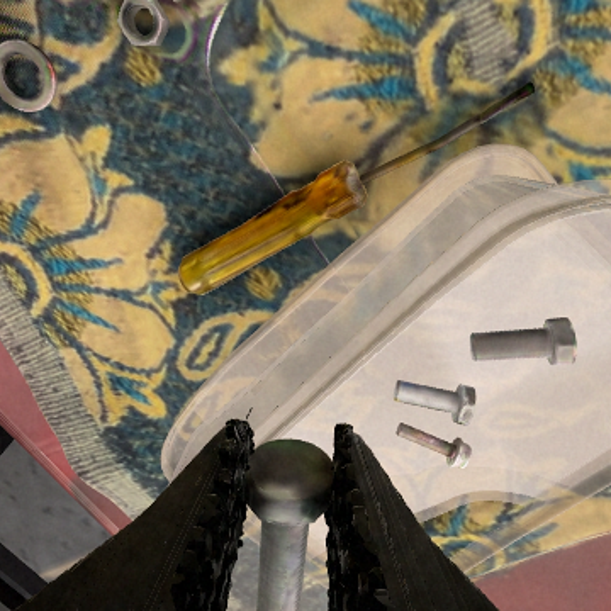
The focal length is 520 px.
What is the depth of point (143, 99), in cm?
19.2
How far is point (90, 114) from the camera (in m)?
0.195
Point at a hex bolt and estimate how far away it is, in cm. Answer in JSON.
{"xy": [459, 397], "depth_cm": 22.2}
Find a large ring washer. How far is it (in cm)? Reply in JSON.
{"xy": [16, 100], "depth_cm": 19.2}
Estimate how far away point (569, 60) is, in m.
0.181
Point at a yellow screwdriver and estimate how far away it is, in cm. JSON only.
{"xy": [207, 263], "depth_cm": 20.1}
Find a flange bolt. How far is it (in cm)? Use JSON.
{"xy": [459, 454], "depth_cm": 23.2}
